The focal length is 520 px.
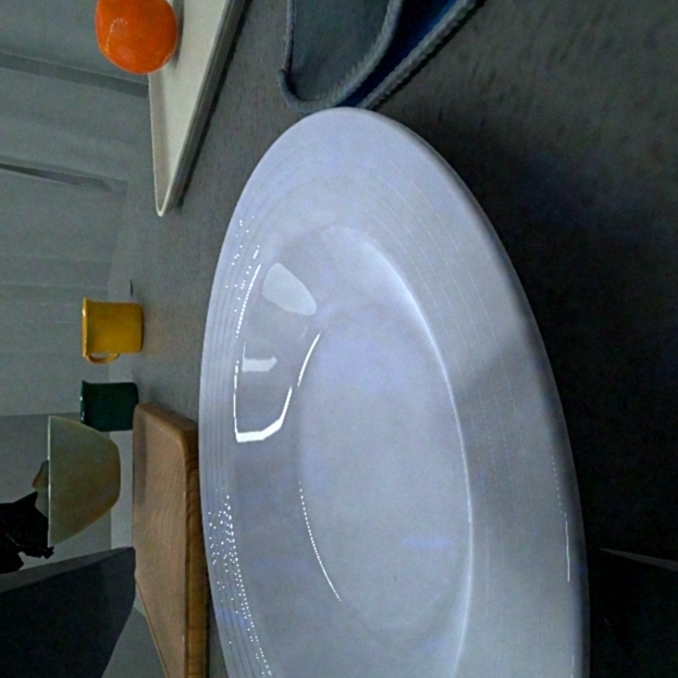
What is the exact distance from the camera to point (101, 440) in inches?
21.64

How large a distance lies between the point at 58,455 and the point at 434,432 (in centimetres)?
46.7

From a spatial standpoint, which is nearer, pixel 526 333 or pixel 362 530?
pixel 526 333

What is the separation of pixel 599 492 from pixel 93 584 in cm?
9.6

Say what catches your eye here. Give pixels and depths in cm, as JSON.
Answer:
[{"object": "plate", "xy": [440, 564], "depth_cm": 14.7}, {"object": "yellow mug", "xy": [108, 318], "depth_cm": 67.2}, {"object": "orange", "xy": [126, 31], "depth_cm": 45.8}, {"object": "bowl", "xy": [85, 469], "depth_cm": 51.3}]

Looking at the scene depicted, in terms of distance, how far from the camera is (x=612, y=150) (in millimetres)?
108

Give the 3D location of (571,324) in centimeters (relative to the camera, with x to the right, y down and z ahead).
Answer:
(5.1, -0.3, 11.5)

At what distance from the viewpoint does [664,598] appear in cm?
7.2

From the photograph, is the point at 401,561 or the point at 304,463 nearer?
the point at 401,561

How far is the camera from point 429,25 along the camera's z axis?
6.15 inches

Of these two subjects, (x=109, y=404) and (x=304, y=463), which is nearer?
(x=304, y=463)

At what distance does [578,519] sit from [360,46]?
157mm

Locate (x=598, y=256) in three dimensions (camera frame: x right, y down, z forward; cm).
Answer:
(5.4, -1.7, 11.0)

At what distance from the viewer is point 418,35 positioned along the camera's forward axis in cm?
16.1

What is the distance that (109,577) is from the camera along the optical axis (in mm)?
79

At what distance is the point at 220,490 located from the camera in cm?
25.2

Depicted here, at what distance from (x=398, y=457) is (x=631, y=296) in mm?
87

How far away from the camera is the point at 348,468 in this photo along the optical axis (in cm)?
19.4
